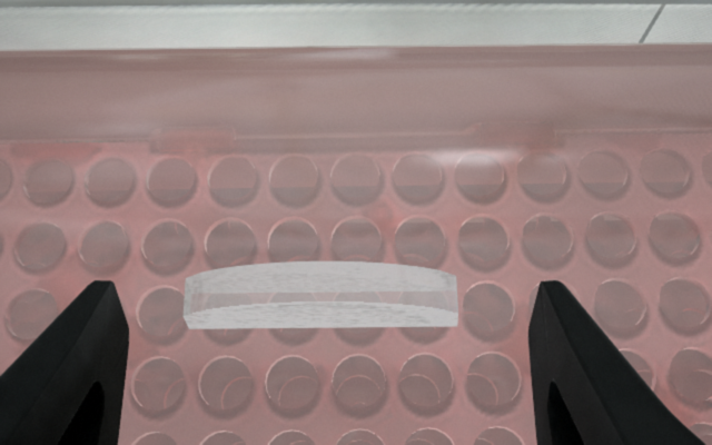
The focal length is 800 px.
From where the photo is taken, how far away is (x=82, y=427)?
0.12 meters

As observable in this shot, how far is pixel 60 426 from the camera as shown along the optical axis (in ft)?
0.34

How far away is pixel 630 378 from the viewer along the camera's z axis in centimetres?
9.8

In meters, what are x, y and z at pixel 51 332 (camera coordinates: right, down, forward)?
(-0.041, 0.015, 0.107)

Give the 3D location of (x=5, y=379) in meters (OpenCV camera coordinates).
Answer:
(-0.043, 0.019, 0.098)

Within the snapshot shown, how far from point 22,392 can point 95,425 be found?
0.02 meters

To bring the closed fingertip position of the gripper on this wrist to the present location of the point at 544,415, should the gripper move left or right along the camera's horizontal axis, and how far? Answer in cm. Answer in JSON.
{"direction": "right", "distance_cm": 3.3}

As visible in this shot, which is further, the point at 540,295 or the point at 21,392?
the point at 540,295

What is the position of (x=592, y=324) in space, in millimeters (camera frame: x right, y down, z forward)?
(32, 14, 109)

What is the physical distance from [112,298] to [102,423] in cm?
1.8

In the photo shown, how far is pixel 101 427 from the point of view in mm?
117

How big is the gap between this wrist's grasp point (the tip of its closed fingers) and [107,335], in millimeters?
34

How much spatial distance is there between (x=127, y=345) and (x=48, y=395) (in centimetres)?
3.2

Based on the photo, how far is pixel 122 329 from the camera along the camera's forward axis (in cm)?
12.7

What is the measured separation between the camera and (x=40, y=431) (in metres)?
0.10

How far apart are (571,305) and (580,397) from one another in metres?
0.02

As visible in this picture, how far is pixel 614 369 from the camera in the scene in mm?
100

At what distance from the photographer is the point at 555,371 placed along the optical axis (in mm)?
113

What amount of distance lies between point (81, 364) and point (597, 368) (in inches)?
2.67

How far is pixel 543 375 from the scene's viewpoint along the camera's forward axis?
0.12m

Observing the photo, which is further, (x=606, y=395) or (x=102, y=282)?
(x=102, y=282)

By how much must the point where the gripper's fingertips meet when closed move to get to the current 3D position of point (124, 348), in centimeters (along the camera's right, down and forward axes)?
(-3.3, 0.7, 0.1)
